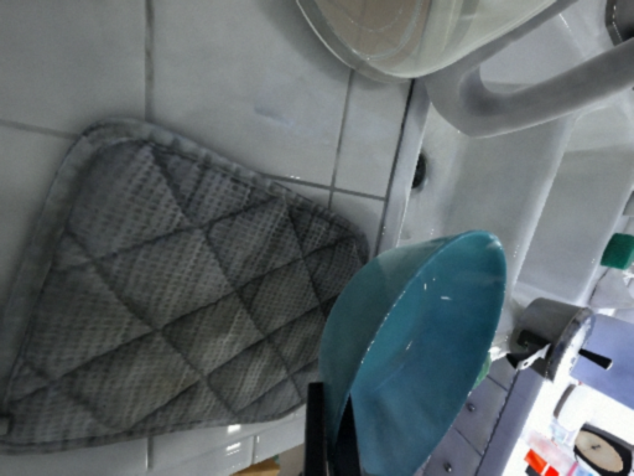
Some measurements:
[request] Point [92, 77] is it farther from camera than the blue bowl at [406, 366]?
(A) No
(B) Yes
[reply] (A) No
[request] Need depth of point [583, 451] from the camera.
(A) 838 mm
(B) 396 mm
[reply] (A) 838 mm
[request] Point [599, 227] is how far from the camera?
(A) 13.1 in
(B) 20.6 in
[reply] (B) 20.6 in
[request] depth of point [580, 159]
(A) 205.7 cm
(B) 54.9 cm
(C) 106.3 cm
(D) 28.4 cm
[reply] (B) 54.9 cm
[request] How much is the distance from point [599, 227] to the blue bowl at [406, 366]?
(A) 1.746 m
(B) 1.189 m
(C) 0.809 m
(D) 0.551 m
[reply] (C) 0.809 m
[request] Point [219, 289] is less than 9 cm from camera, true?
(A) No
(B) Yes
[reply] (A) No
